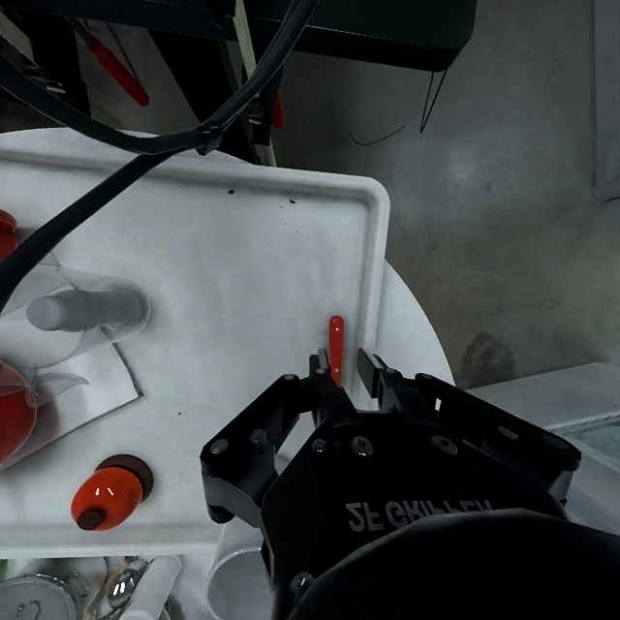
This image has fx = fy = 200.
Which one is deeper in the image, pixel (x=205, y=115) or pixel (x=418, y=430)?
Pixel (x=205, y=115), it's more distant.
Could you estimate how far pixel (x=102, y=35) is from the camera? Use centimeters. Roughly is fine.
Looks like 81 cm.
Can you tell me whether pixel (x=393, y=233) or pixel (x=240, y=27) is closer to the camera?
Pixel (x=240, y=27) is closest.
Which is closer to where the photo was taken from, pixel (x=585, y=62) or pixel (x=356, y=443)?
That would be pixel (x=356, y=443).
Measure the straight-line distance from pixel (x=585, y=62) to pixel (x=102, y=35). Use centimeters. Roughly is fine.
They're about 218 cm apart.
